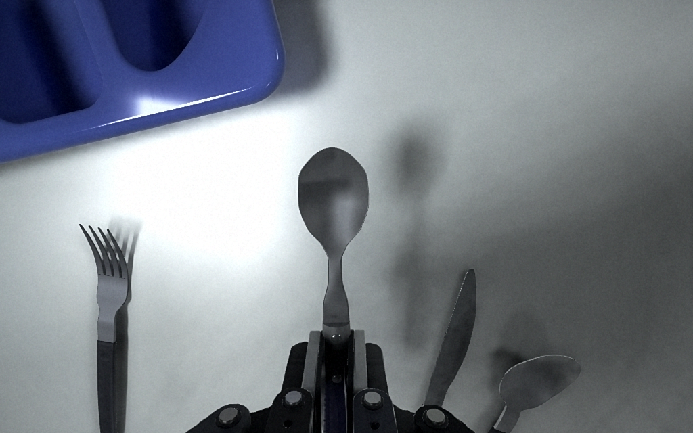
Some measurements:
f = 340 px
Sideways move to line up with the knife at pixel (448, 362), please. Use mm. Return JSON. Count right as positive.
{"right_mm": 73}
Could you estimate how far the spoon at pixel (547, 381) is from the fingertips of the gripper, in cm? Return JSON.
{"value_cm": 17.4}
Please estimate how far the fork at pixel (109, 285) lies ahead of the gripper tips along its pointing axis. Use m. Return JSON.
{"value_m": 0.072}
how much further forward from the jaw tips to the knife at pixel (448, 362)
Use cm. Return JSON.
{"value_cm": 7.0}
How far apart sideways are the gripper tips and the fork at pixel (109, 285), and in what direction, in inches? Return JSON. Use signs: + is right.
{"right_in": -5.8}
